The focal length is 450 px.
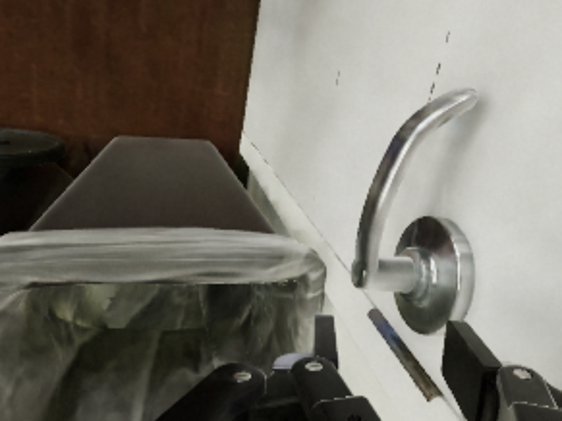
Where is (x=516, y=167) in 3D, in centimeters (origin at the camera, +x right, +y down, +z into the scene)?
(14.1, -2.6, 25.9)

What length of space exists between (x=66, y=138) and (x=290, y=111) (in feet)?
1.97

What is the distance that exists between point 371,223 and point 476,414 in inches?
6.78

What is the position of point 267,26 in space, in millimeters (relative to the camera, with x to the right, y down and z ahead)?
(-24, -378, 966)

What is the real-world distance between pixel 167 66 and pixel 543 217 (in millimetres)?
982

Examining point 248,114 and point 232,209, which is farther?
point 248,114

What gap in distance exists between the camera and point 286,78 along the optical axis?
785mm

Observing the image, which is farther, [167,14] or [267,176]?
[167,14]

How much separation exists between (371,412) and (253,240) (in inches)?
17.94

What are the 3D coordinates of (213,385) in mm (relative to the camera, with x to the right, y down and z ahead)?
(-16, 42, 106)

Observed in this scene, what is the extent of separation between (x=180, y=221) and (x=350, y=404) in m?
0.56

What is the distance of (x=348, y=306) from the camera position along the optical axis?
1.531ft

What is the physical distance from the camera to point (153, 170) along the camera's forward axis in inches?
33.40

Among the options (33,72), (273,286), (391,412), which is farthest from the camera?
(33,72)

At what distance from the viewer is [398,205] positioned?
387mm

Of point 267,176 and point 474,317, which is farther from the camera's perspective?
point 267,176

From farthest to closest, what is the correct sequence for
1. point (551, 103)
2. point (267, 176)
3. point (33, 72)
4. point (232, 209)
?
point (33, 72)
point (267, 176)
point (232, 209)
point (551, 103)

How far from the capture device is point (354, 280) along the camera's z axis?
30.9cm

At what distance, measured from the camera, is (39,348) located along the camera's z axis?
566 millimetres

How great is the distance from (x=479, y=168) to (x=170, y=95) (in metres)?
0.92

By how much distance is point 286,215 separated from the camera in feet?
2.35

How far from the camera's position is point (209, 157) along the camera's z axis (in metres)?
0.98

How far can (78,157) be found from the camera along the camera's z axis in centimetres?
109.9
